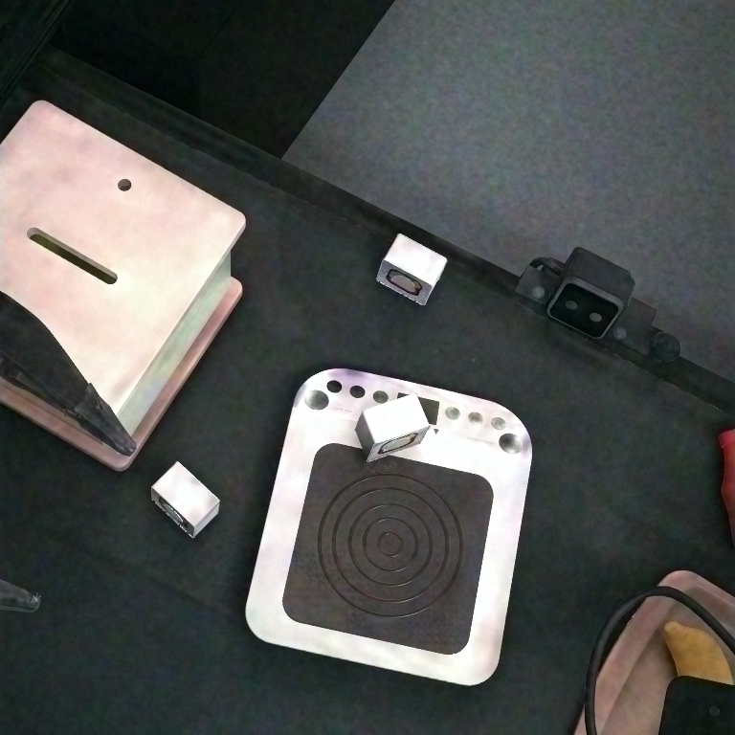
Input: Guess how far the white toy cooker @ column 358, row 569 is from the lens. Measure in cm.
Output: 76.0 centimetres
Input: depth from camera for the spot at pixel column 484, row 334
Measure in cm.
Output: 85.5 centimetres
Input: Estimate the camera's range to the spot at pixel column 82, row 170. Measure in cm.
Output: 74.1 centimetres
Input: How far is the spot at pixel column 424, row 215 from me, looking through this camera, in cm?
Output: 172.6 centimetres
Input: How much distance separates the camera from the spot at pixel column 185, row 619, in cm?
Output: 77.0 centimetres
Input: Are the camera and the spot at pixel column 385, row 223 separated by more than 70 centimetres? (yes/no)
Output: Yes
